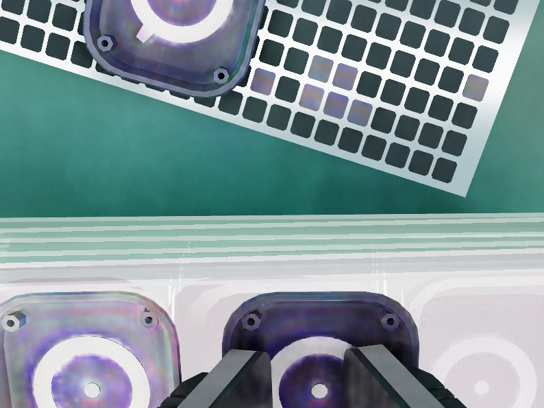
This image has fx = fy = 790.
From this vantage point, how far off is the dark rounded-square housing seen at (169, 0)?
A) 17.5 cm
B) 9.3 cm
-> A)
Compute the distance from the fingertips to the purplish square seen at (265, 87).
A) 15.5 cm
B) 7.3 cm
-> B)
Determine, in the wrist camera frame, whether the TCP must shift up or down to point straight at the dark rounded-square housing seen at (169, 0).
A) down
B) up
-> B)
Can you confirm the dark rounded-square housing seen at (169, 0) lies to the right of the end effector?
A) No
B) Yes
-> A)
